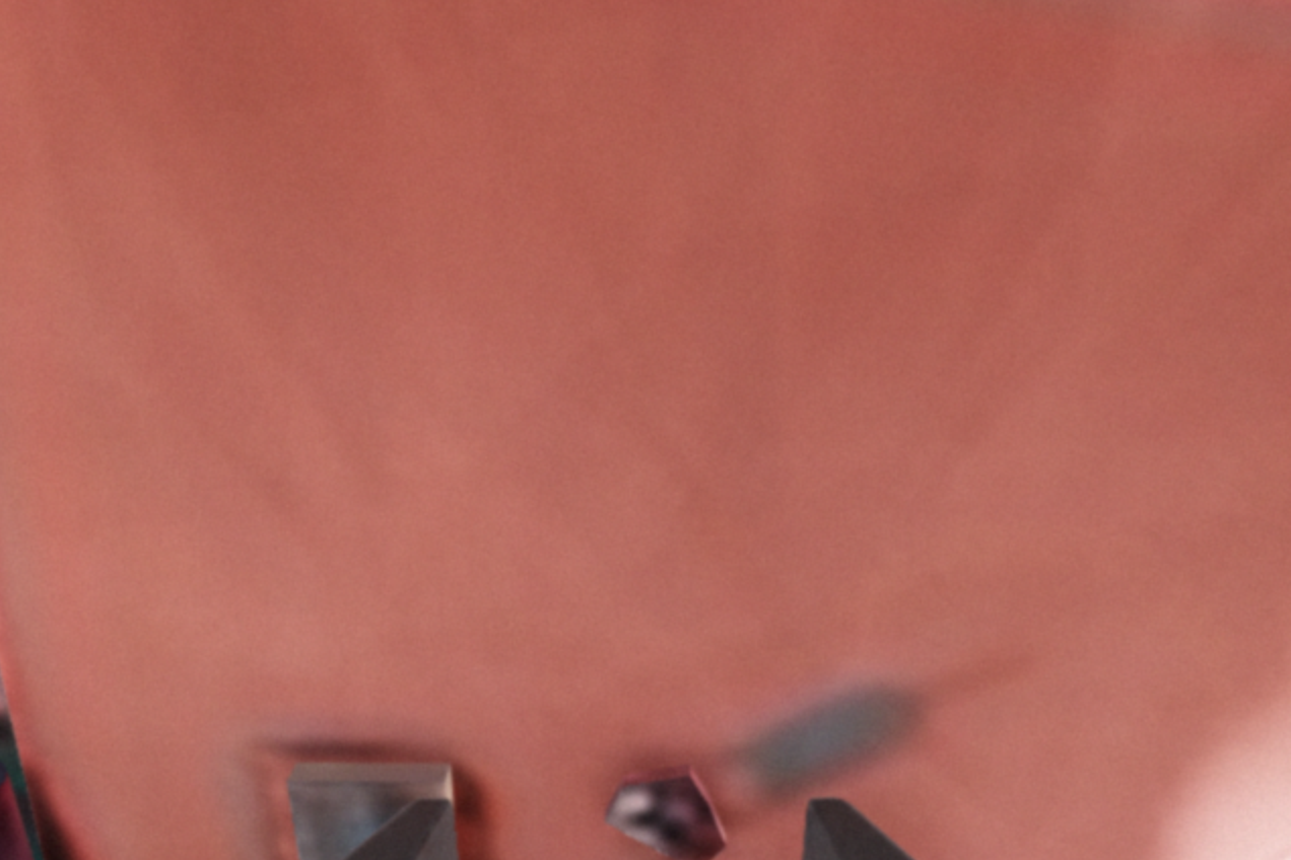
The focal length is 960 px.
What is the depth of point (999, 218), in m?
0.07
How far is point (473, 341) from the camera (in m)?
0.07
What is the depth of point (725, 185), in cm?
7.0
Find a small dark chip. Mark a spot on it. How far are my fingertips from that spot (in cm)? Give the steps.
Where the fingertips would meet: at (630, 859), depth ≈ 7.9 cm
Small dark chip: at (650, 800), depth ≈ 8.9 cm
Ahead = object depth − fingertip depth = 8.9 − 7.9 = 1.0 cm
Right of the fingertips ≈ 0.2 cm
Down from the fingertips ≈ -0.2 cm
Distance = √(ahead² + right² + down²) = √(1.0² + 0.2² + (-0.2)²) = 1.0 cm
